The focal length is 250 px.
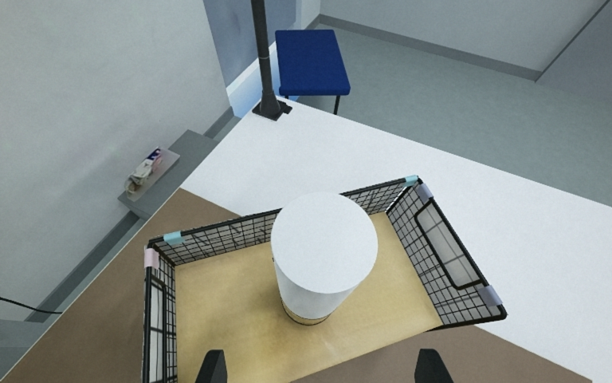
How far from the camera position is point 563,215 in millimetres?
539

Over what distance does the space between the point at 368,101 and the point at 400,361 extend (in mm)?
1791

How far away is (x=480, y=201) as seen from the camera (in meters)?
0.549

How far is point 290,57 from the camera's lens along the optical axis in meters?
1.401

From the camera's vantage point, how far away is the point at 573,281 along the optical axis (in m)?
0.464

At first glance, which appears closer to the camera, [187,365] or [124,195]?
[187,365]

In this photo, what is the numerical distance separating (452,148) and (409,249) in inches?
63.25

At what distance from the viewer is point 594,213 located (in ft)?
1.785

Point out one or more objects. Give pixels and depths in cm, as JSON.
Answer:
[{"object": "stool seat", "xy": [311, 65], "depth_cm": 137.0}, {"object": "white cylinder bottle", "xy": [337, 241], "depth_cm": 13.1}]

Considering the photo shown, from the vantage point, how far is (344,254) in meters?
0.127

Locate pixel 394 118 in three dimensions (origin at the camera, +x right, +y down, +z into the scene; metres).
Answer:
(0.632, -0.523, 1.790)

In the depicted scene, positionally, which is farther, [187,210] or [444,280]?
[187,210]

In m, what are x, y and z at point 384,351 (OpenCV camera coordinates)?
(0.123, 0.251, 0.391)

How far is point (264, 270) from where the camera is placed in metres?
0.297

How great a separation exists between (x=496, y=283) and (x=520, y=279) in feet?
0.161

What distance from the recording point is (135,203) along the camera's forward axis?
1.116 metres

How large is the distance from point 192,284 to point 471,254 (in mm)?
492

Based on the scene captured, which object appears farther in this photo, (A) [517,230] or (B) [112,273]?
(A) [517,230]
